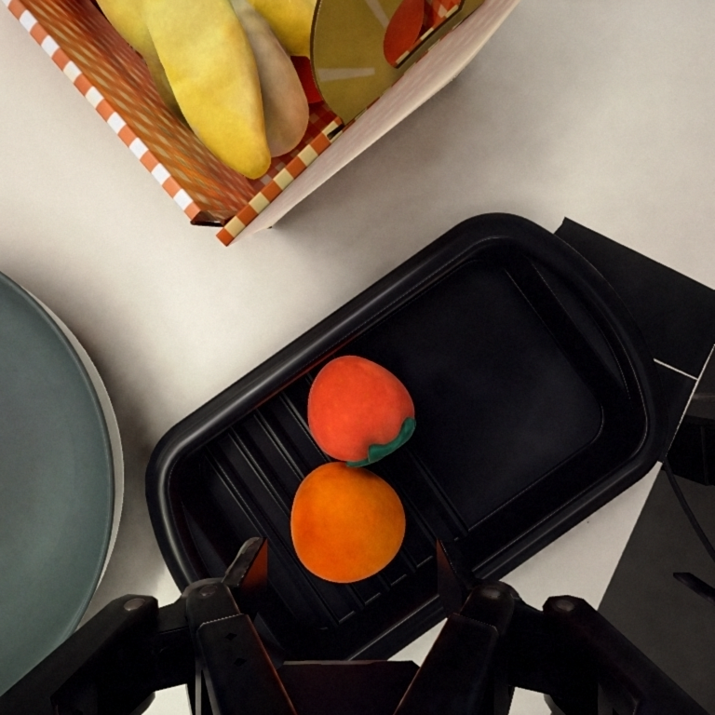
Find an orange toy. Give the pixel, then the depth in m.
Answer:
(330,504), 0.179 m

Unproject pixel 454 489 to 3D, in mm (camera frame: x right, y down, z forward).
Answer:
(54, 72, 221)

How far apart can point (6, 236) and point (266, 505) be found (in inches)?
8.26

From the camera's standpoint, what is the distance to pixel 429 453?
0.222 metres

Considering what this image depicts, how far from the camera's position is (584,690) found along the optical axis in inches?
4.07

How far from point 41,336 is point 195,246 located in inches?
3.77

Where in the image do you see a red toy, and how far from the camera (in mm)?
(350, 431), 171 mm

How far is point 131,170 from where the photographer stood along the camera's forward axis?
22.6 centimetres

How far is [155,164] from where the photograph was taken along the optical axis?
0.124 meters

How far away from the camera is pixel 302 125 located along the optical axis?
0.176m

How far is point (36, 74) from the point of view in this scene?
8.94 inches

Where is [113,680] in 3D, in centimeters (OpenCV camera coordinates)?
(-6.4, 8.4, 10.5)

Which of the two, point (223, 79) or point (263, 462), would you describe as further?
point (263, 462)

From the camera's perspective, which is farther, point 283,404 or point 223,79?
point 283,404

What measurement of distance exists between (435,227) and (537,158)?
7.0cm

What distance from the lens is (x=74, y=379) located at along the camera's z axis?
21.8 cm

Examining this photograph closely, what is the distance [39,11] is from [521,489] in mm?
284

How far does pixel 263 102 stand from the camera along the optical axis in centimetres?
16.2

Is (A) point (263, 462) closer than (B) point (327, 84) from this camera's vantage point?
No
